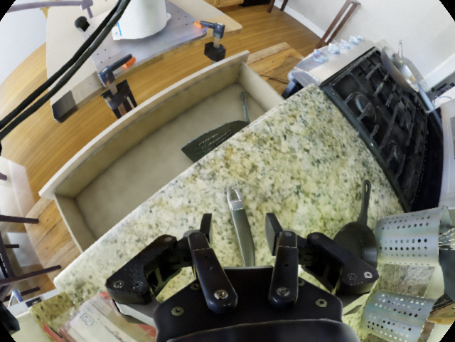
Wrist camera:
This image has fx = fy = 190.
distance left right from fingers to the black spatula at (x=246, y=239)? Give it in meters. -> 0.019 metres to the right
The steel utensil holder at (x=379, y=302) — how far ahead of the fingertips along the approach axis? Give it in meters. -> ~0.036 metres
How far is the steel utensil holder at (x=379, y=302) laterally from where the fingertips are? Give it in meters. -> 0.343 metres to the right
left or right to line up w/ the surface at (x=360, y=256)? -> Right
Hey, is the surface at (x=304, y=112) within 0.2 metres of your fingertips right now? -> No
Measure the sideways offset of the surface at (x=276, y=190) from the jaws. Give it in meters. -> 0.078 metres to the right
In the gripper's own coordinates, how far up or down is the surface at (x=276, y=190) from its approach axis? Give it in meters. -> 0.019 metres down
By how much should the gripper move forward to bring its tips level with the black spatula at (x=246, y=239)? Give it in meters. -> ~0.097 metres
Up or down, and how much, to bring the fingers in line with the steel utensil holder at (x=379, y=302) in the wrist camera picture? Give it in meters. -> 0.270 metres down
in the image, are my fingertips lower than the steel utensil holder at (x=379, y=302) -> No
